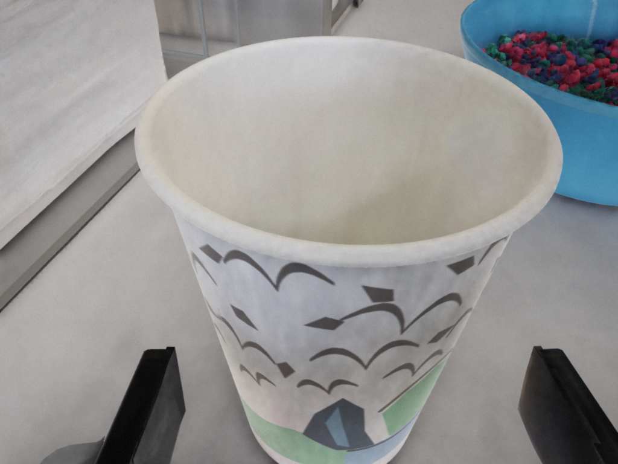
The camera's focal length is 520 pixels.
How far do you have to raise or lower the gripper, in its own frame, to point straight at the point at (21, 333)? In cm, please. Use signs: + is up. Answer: -4.1
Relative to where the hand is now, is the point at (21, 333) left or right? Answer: left
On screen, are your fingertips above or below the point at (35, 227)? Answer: below
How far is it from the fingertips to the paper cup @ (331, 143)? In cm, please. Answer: 6.1
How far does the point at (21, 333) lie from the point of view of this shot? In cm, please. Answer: 20.9
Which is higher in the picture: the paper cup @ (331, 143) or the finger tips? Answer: the paper cup @ (331, 143)
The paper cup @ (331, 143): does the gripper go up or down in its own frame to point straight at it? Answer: up
